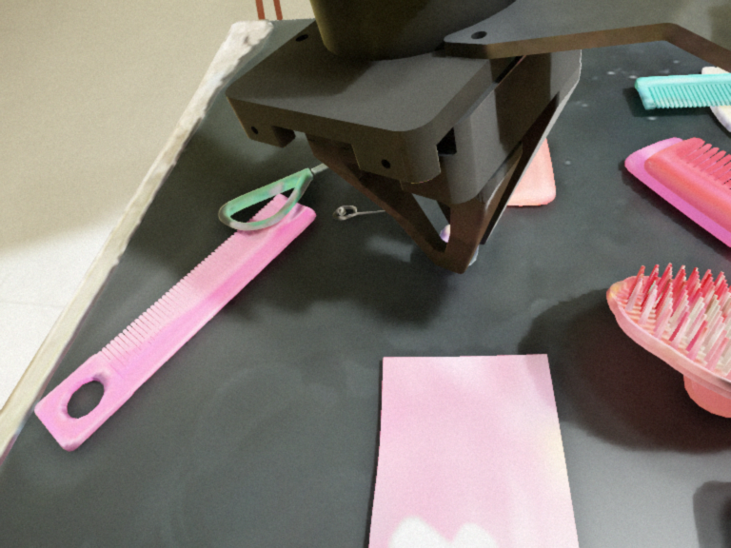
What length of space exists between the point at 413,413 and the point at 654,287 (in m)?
0.090

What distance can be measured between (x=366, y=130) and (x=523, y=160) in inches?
3.14

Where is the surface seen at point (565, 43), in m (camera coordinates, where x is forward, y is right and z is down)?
(0.088, 0.039, -0.045)

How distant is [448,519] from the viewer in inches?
5.56

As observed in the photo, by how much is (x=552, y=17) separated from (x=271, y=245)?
15.7 centimetres

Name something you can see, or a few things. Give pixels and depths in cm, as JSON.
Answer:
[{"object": "teal comb", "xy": [711, 88], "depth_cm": 24.4}, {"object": "green-handled scissors", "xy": [225, 211], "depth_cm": 23.0}, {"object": "pink comb", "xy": [254, 258], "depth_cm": 21.6}, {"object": "red comb", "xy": [669, 165], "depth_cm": 20.7}, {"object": "red hairbrush", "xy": [682, 340], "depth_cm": 13.5}]

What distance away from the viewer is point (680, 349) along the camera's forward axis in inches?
5.08

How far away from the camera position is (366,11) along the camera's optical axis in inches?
3.93

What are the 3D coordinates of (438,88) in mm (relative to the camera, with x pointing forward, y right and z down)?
(93, 15, -38)

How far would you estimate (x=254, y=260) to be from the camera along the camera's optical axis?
8.48 inches

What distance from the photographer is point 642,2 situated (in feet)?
0.285

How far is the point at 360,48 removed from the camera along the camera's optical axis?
10.8cm

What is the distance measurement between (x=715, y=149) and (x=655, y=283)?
0.112 meters

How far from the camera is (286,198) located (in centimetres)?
23.9

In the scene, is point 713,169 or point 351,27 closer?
point 351,27

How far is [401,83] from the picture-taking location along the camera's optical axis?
0.322ft

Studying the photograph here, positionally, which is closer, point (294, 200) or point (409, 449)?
point (409, 449)

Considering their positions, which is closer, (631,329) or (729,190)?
(631,329)
